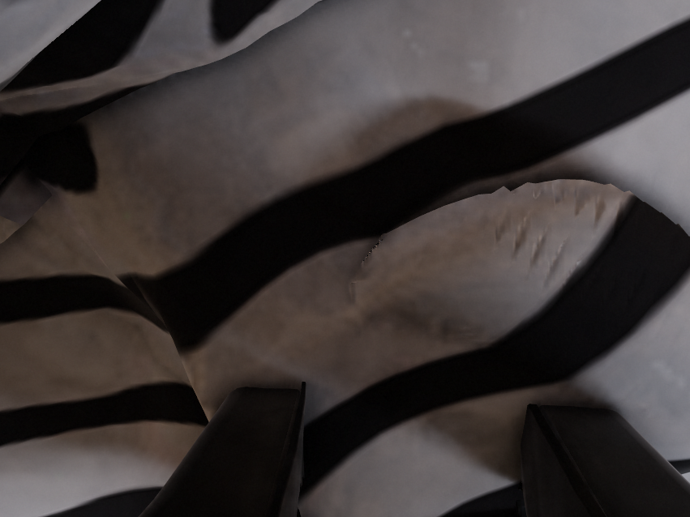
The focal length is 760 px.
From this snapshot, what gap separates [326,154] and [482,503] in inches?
1.54

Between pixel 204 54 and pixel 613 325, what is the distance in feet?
0.13

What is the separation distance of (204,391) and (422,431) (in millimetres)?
22

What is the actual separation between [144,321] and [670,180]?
2.38 inches

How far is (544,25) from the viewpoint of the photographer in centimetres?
6.3

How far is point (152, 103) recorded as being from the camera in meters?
0.07

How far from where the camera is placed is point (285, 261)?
7.3cm

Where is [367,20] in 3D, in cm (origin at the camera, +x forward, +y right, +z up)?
(6.8, 0.2, 2.1)

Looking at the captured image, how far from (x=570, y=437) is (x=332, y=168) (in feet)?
0.11

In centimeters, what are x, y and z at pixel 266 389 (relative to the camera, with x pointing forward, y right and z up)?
(7.5, -0.8, -1.3)

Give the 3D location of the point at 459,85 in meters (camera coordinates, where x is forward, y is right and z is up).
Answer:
(0.067, 0.010, 0.015)

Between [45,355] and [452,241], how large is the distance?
2.34 inches

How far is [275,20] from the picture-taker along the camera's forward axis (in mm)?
63

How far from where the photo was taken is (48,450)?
10.4 centimetres

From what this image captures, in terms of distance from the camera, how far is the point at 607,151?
0.07m

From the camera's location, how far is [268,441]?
64 mm

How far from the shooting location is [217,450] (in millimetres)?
63

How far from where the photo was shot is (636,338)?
0.201 ft
